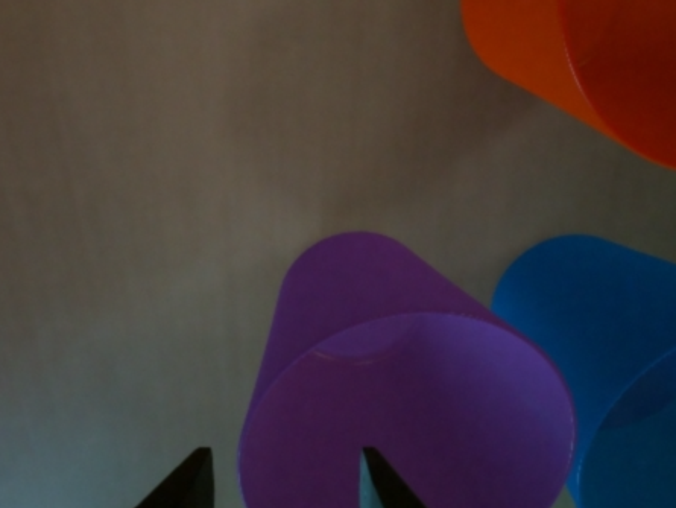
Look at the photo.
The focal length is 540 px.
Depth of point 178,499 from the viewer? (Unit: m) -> 0.086 m
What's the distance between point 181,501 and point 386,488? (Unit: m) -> 0.034 m
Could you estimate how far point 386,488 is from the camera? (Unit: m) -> 0.092 m
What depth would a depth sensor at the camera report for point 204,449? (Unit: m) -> 0.109 m
